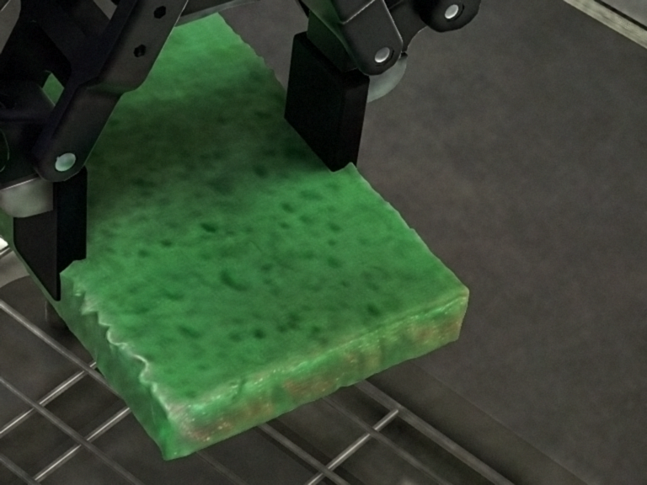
greater camera distance (the spot at (365, 228), the spot at (435, 172)): spot at (435, 172)
greater camera distance (the spot at (580, 114), the sink grid located at (393, 403)): sink grid located at (393, 403)
greater camera distance (the spot at (84, 247), the spot at (390, 160)): spot at (390, 160)
greater camera distance (the spot at (360, 478), the spot at (385, 321)): spot at (360, 478)
true distance the spot at (360, 478) to the sink grid located at (393, 403) (millimeters): 32
measured distance the spot at (390, 160) to the spot at (580, 114) (millimeters): 95
